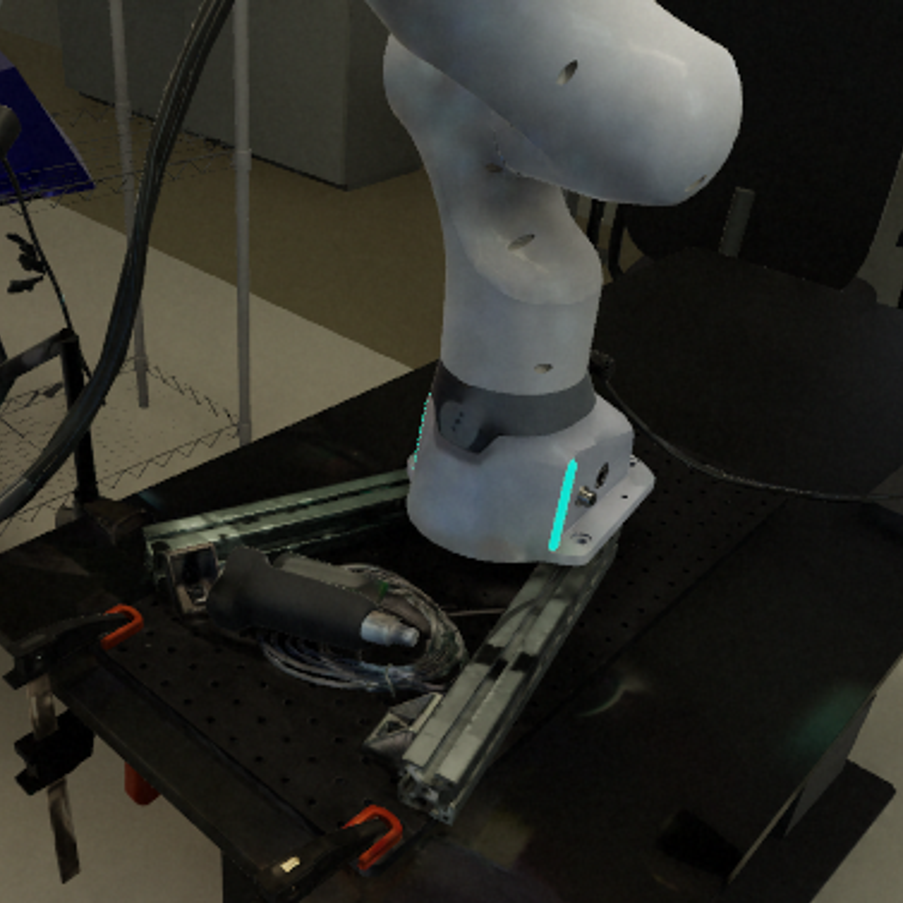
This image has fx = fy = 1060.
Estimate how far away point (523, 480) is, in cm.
78.7
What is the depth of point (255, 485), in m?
1.005
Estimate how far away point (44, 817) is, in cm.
160.2
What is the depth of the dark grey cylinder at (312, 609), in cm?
81.5
